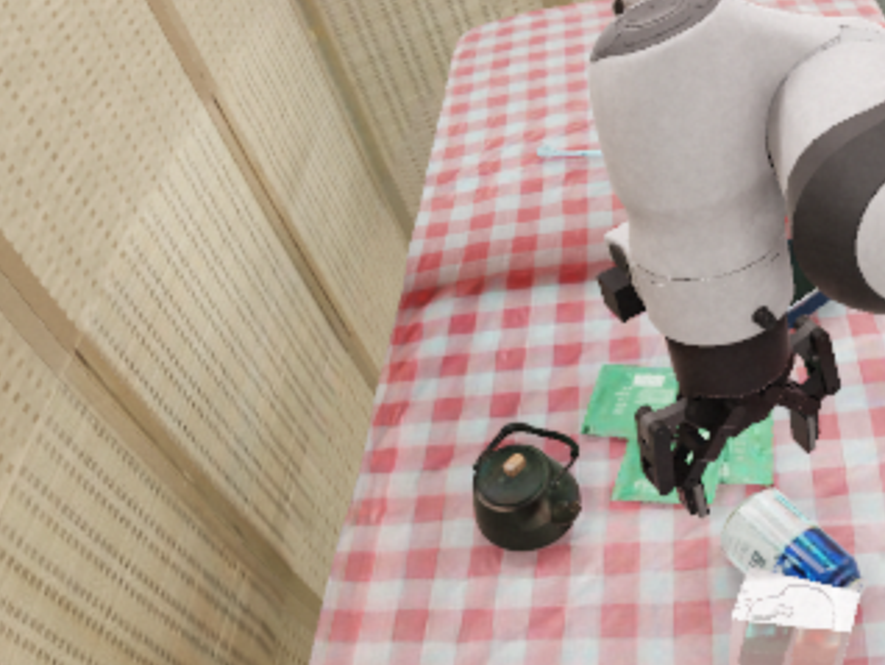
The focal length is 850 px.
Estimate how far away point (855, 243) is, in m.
0.307
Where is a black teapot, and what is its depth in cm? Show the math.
Position in the image: (555, 502)
Edge pixels: (527, 422), (527, 550)
Size in the image = 550 - 422 = 128 px
Physical size ≈ 11.5 cm
Distance from the camera = focal length × physical size / size in the image = 850 × 11.5 / 128 = 76.4 cm
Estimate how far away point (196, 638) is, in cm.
98.8
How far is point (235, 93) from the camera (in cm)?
125.0
